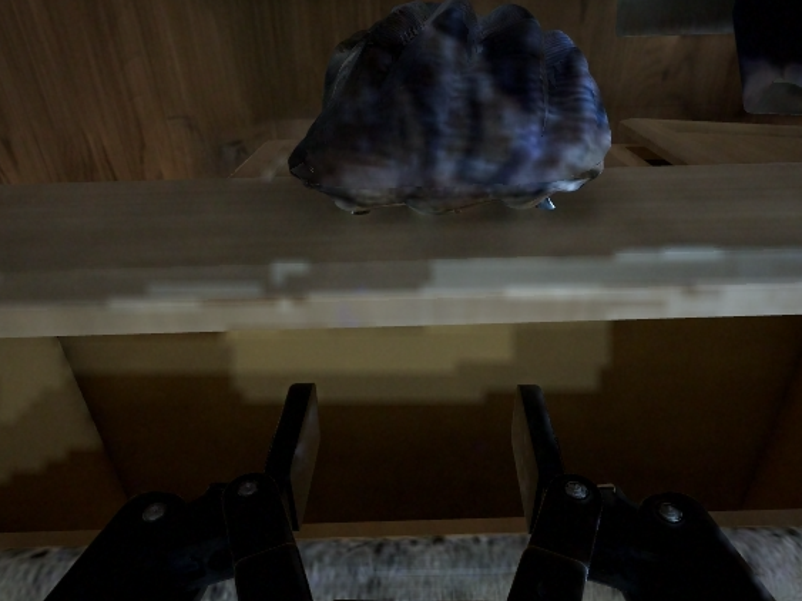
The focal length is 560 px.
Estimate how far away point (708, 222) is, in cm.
20.8
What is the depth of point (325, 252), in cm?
19.2
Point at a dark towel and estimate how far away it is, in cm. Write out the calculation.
Pixel: (517, 100)
Endpoints: (321, 107), (603, 107)
Apparent span = 603 - 321 = 282 px
Real span ≈ 10.7 cm
Distance from the camera = focal length * real span / apparent span = 560 * 10.7 / 282 = 21.2 cm
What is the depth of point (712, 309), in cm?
18.4
